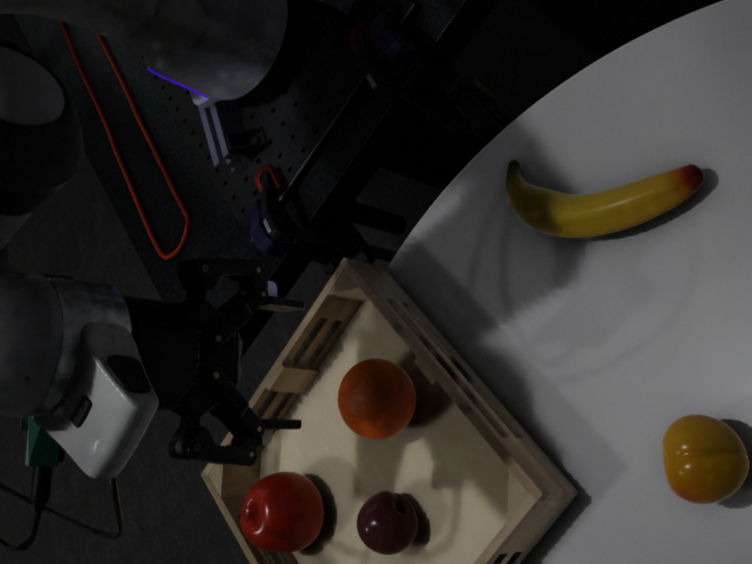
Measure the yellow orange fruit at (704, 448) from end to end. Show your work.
Physical span: about 5.9 cm
Edges: (700, 414), (711, 503)
Span in pixels = sqrt((711 - 700)^2 + (503 - 414)^2) = 90 px
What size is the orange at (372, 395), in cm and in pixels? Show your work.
Physical span: about 7.0 cm
Edges: (348, 370), (404, 427)
Span in pixels = sqrt((404 - 348)^2 + (427 - 370)^2) = 80 px
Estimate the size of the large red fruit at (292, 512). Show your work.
Physical span: about 7.7 cm
Edges: (240, 512), (323, 512)
Span in pixels = 323 - 240 = 83 px
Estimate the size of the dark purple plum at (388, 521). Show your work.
Physical span: about 5.3 cm
Edges: (365, 545), (409, 501)
Span in pixels = sqrt((409 - 365)^2 + (545 - 501)^2) = 62 px
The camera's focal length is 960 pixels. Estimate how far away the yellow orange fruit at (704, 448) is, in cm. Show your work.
Depth = focal length * physical span / span in pixels = 960 * 5.9 / 90 = 62.9 cm
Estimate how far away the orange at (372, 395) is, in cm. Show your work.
Depth = focal length * physical span / span in pixels = 960 * 7.0 / 80 = 84.0 cm
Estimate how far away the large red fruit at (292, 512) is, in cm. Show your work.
Depth = focal length * physical span / span in pixels = 960 * 7.7 / 83 = 89.1 cm
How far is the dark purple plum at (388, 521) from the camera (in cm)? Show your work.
Depth = focal length * physical span / span in pixels = 960 * 5.3 / 62 = 82.1 cm
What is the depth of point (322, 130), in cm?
99.0
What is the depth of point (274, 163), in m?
1.031
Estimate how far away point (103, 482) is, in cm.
244.7
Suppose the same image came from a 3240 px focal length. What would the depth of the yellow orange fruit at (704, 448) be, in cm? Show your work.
Depth = focal length * physical span / span in pixels = 3240 * 5.9 / 90 = 212.4 cm
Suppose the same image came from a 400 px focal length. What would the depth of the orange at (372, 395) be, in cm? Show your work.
Depth = focal length * physical span / span in pixels = 400 * 7.0 / 80 = 35.0 cm
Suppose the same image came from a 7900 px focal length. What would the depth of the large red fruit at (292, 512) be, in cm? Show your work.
Depth = focal length * physical span / span in pixels = 7900 * 7.7 / 83 = 732.9 cm
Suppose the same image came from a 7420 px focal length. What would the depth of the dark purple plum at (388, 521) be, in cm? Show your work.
Depth = focal length * physical span / span in pixels = 7420 * 5.3 / 62 = 634.3 cm
